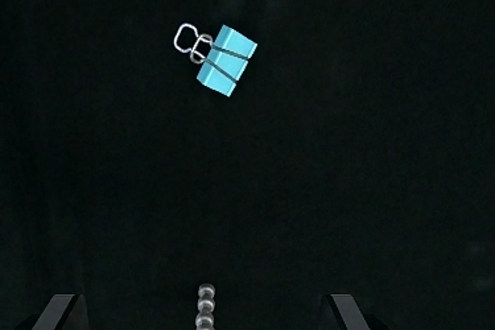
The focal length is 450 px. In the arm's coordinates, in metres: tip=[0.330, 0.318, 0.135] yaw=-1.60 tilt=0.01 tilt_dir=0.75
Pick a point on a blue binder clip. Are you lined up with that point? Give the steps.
Blue binder clip: pixel (218, 69)
Going straight down, the gripper lands at: (212, 166)
Gap right in the image ≈ 0.003 m
Gap up in the image ≈ 0.057 m
Image right, in the arm's axes = (cos(yaw), sin(yaw)) = (cos(-1.60), sin(-1.60)) = (-0.029, -1.000)
Image up, in the arm's axes = (-sin(yaw), cos(yaw)) = (1.000, -0.029)
Move = gap right * image right + gap up * image up = 0.003 * (-0.029, -1.000) + 0.057 * (1.000, -0.029) = (0.057, -0.005) m
New position = tip + move = (0.330, 0.318) + (0.057, -0.005) = (0.387, 0.313) m
Length of the move = sqrt(0.057^2 + (-0.005)^2) = 0.057 m
Lined up (within 0.02 m)? 0.057 >= 0.02, so no
